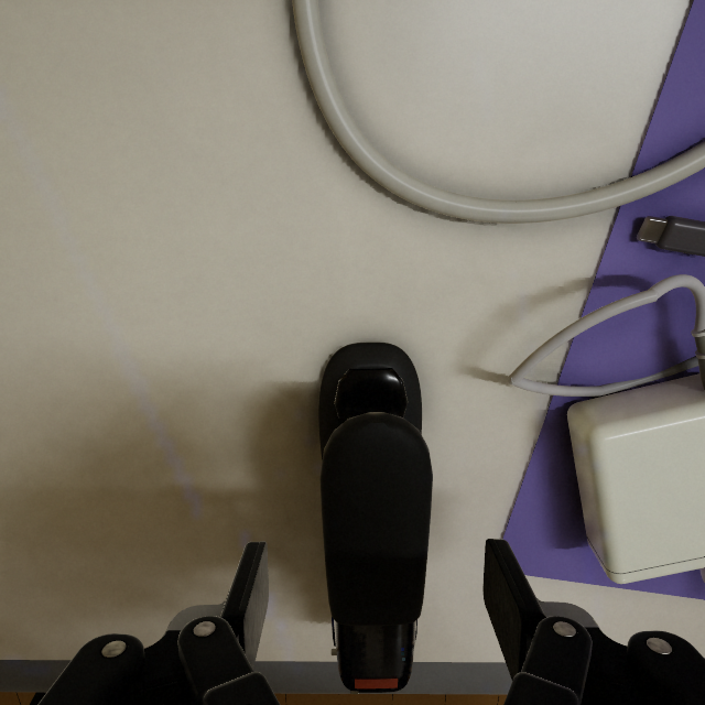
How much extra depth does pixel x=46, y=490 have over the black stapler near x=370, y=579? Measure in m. roughly 0.055 meters
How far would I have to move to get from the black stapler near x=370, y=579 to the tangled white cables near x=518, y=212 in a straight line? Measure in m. roughly 0.122 meters
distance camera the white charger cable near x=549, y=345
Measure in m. roughly 0.166 meters
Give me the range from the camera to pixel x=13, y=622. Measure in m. roughly 0.253 meters
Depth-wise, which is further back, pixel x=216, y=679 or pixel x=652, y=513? pixel x=652, y=513
